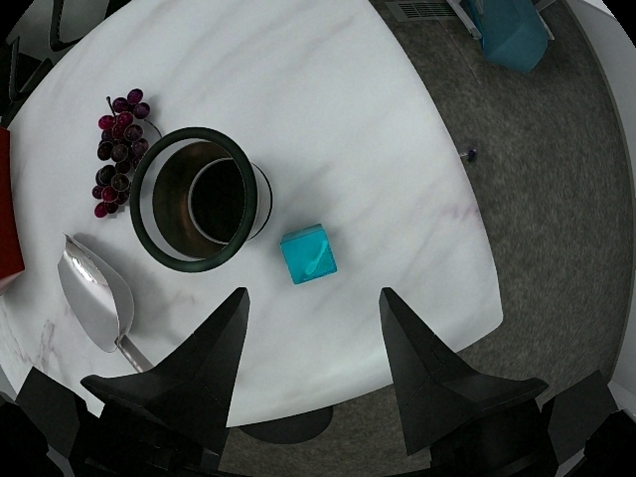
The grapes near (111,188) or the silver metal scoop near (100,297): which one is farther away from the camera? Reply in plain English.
Seen from the camera, of the grapes near (111,188) and the silver metal scoop near (100,297) the further one is the silver metal scoop.
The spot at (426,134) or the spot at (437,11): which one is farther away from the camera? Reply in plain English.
Seen from the camera, of the spot at (426,134) and the spot at (437,11) the further one is the spot at (437,11).
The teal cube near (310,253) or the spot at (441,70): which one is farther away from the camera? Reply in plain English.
Seen from the camera, of the teal cube near (310,253) and the spot at (441,70) the further one is the spot at (441,70).
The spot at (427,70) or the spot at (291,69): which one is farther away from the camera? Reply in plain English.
Seen from the camera, of the spot at (427,70) and the spot at (291,69) the further one is the spot at (427,70).
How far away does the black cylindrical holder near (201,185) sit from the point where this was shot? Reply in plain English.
In this image, the depth of the black cylindrical holder near (201,185) is roughly 22.9cm.
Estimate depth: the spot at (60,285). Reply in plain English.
The picture puts the spot at (60,285) at a depth of 23.7cm.
